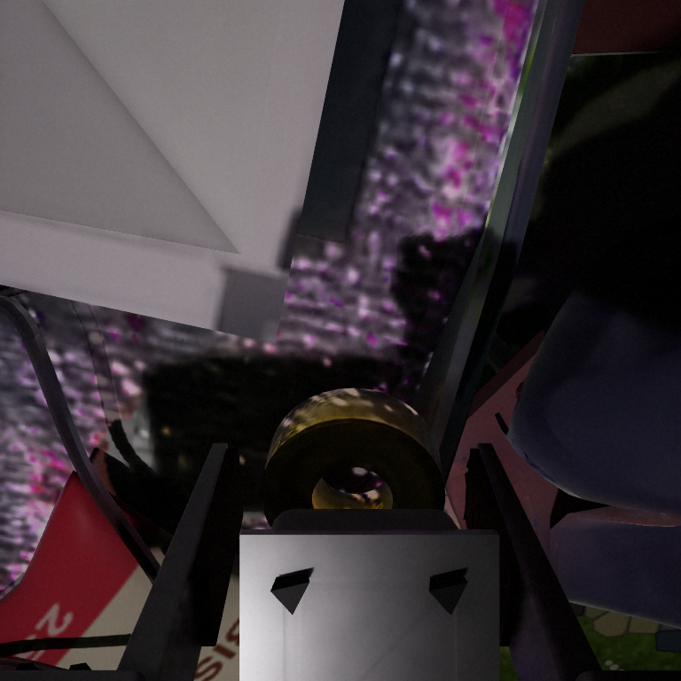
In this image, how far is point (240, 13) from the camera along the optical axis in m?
0.094

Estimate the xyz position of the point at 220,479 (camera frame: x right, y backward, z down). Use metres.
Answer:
(-0.028, -0.153, 0.032)

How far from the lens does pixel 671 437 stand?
294 millimetres

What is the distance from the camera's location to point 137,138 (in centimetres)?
10.7

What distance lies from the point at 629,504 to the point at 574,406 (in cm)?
5.9

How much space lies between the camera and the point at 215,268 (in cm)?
10.6

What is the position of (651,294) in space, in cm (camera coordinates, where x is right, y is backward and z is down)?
(14.8, -31.4, -2.2)

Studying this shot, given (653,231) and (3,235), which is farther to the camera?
(653,231)

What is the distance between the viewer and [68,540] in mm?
171

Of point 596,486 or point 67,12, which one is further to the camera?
point 596,486

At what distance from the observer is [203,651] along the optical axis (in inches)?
7.24

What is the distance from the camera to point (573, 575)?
60.4 centimetres

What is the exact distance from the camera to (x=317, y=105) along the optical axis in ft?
0.316

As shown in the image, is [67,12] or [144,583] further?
[144,583]

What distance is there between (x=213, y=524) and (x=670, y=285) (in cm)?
25.7

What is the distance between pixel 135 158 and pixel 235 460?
8.0cm

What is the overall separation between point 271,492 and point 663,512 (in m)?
0.253
